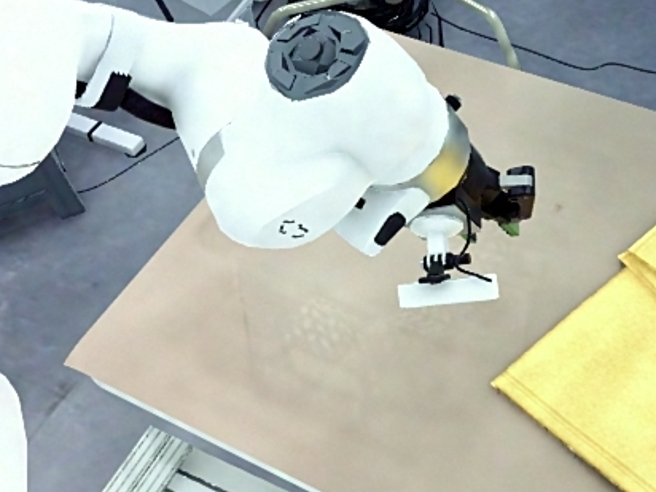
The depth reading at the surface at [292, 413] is 98.5 cm.
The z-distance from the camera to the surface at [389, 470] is 93.3 cm.
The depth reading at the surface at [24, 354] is 220.7 cm.
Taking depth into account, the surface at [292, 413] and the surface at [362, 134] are 39.7 cm apart.
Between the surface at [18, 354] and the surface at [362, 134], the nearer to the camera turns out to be the surface at [362, 134].
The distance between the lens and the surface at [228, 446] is 97.8 cm.
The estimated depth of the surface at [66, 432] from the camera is 206.9 cm.
